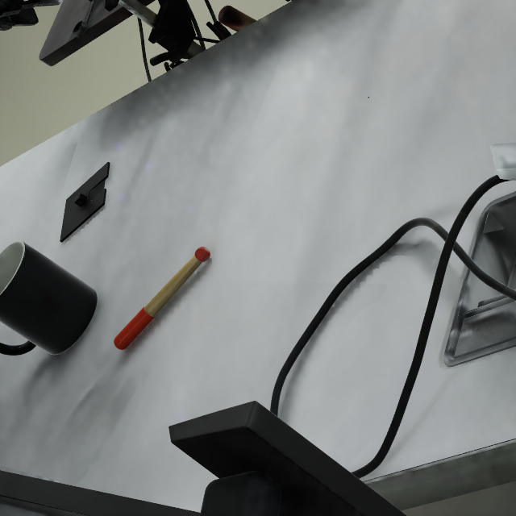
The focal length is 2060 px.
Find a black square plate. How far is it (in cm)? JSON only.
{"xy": [85, 205], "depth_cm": 232.5}
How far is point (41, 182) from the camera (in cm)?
249.0
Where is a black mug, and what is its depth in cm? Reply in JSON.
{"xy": [57, 304], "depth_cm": 211.3}
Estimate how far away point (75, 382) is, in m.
2.080
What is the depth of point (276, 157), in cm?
200.9
